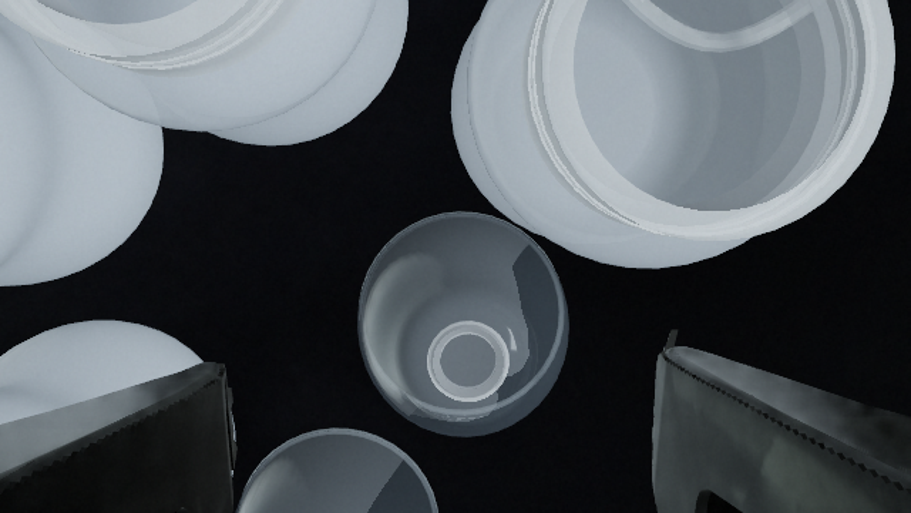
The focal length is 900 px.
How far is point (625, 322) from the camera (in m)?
0.199
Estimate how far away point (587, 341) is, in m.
0.199
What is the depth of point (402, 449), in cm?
20.1
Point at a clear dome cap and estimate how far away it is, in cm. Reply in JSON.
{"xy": [487, 278], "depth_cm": 15.8}
